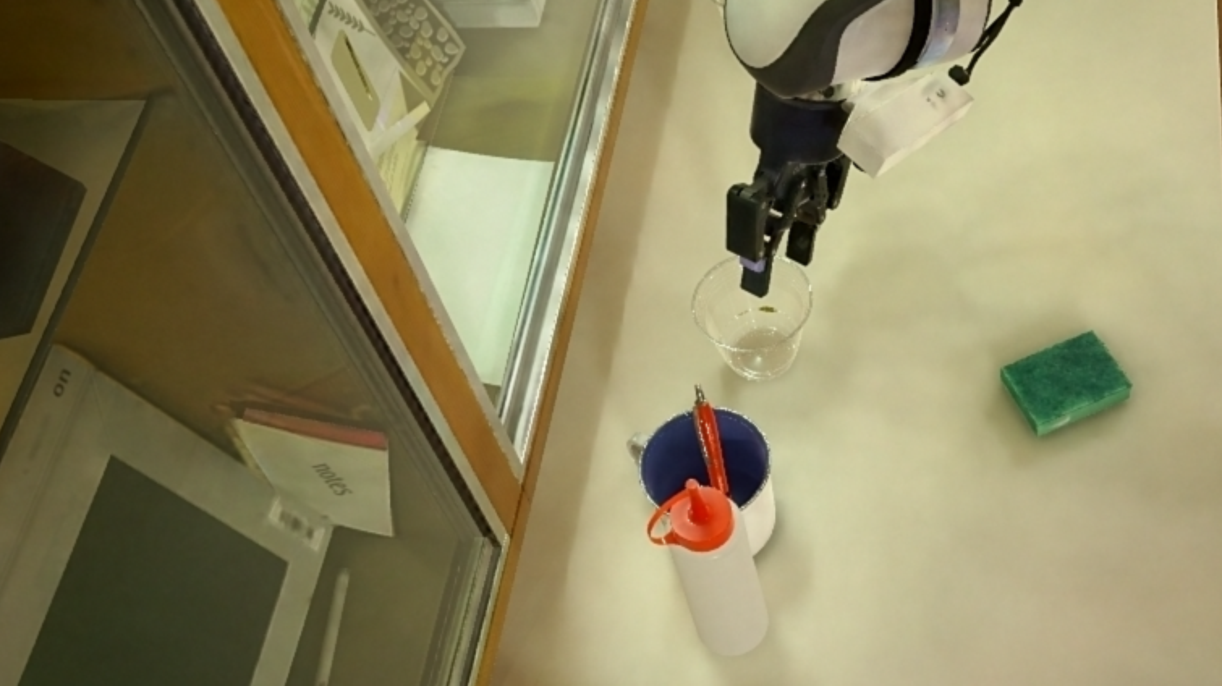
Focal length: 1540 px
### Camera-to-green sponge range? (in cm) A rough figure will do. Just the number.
118

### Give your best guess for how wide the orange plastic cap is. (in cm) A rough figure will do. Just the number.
5

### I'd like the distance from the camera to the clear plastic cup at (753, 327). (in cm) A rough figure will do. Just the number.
128

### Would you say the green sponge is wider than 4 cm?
yep

